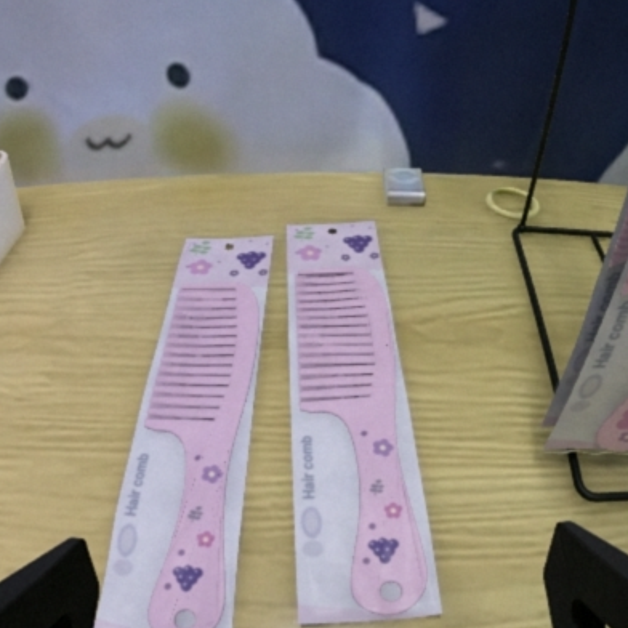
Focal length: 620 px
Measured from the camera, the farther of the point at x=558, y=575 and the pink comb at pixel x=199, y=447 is the pink comb at pixel x=199, y=447.
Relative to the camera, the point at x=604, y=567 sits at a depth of 8 centimeters.
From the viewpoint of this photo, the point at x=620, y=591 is 7 centimeters away.
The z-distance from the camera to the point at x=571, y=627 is 9 centimeters.
